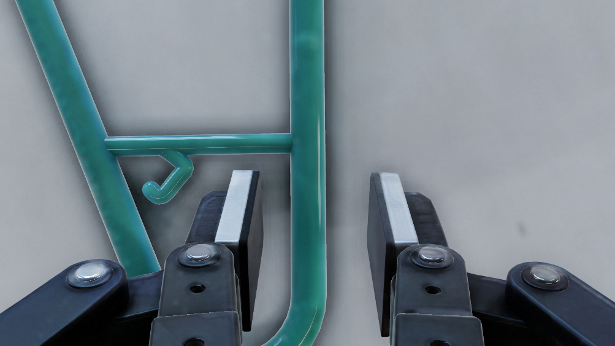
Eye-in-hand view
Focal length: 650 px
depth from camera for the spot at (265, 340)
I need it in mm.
The depth is 171 millimeters.
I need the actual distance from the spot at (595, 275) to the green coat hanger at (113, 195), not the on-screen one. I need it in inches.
roughly 5.0 inches
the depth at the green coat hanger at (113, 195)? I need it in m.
The depth is 0.164 meters.
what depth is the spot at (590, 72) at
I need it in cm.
The spot at (590, 72) sits about 17.7 centimeters away.
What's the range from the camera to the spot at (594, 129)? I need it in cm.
17.6 centimeters, roughly.
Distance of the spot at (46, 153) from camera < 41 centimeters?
Yes.
